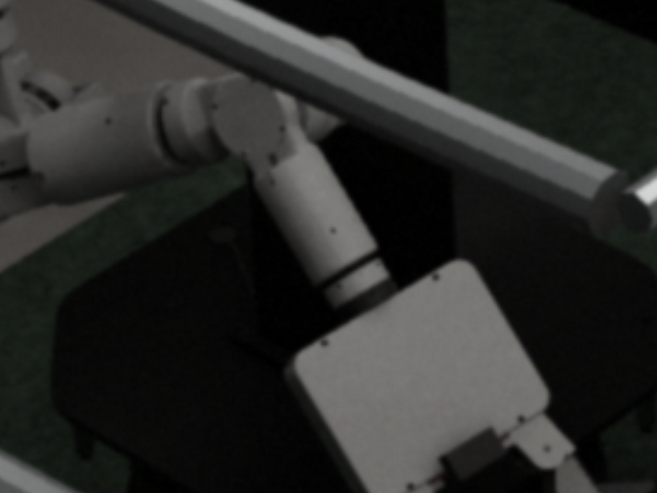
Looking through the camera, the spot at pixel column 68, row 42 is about 4.4 m away.
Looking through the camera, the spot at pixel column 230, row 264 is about 3.6 m away.
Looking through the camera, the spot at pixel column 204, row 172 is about 4.2 m away.
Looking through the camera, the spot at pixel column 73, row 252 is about 4.1 m away.
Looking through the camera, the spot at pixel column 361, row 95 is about 1.3 m away.
